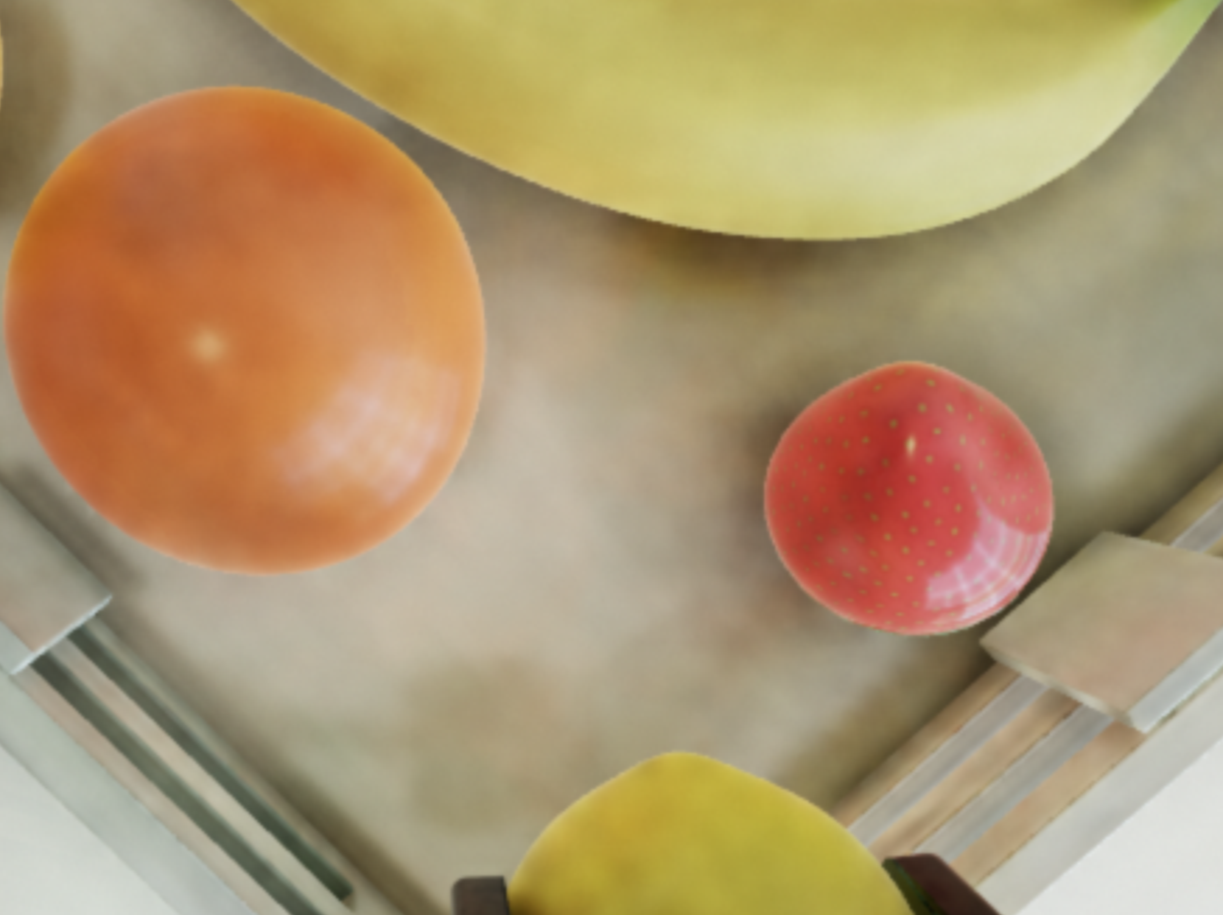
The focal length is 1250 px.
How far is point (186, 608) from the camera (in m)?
0.233
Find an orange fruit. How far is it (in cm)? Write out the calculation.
Location: (253, 284)
Opposite edges: (243, 87), (243, 573)
Size in the image = 573 − 87 = 486 px
Real size ≈ 6.6 cm
Distance from the camera = focal length × real size ÷ size in the image = 1250 × 6.6 ÷ 486 = 17.0 cm
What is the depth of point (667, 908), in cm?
13.8
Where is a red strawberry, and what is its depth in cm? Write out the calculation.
Location: (930, 521)
Opposite edges: (811, 404), (1010, 602)
Size in the image = √((1010 − 811)² + (602 − 404)²) = 281 px
Real size ≈ 4.4 cm
Distance from the camera = focal length × real size ÷ size in the image = 1250 × 4.4 ÷ 281 = 19.6 cm
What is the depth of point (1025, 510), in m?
0.193
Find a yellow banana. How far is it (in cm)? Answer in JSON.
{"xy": [549, 54], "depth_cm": 18.2}
